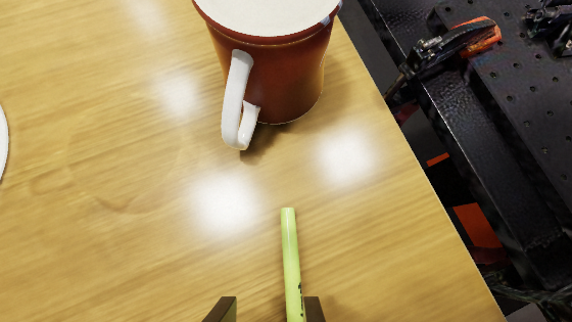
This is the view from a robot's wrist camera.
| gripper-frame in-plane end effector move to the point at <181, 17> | 98 mm to the left and 240 mm up |
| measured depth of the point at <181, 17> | 240 mm |
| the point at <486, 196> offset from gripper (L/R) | 175 mm to the right |
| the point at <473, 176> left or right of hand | Right |
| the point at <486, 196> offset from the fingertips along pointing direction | 84 mm |
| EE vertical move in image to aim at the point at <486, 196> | Up |
